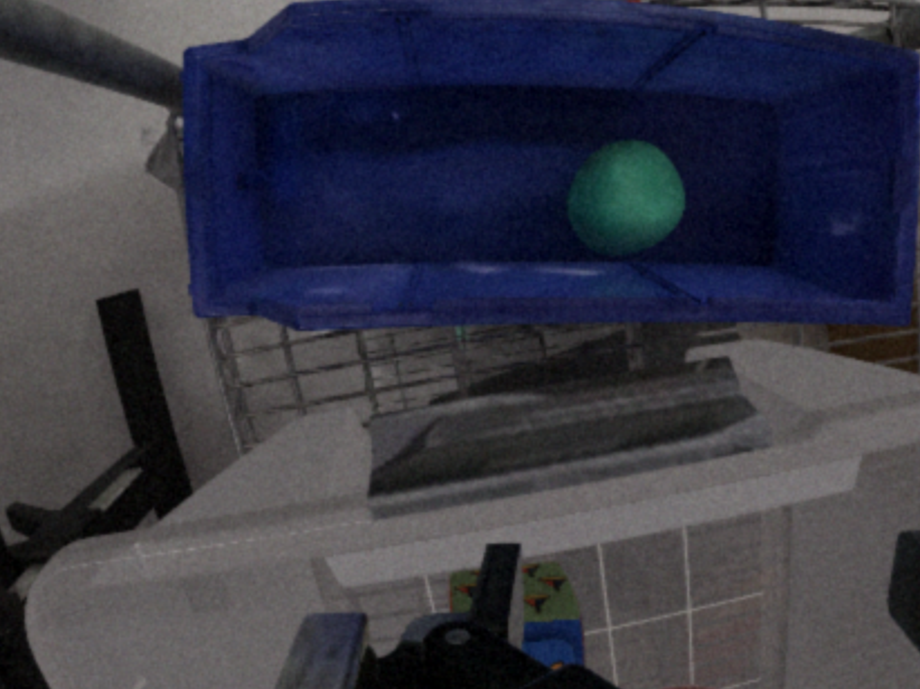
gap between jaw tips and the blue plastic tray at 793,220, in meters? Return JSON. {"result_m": 0.307}
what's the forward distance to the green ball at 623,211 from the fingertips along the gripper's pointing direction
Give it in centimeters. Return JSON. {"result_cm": 22.1}
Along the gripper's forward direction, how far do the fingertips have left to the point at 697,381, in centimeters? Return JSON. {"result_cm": 5.7}
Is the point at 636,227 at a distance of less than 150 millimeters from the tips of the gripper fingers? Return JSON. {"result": false}
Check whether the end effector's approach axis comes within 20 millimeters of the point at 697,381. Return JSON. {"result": false}
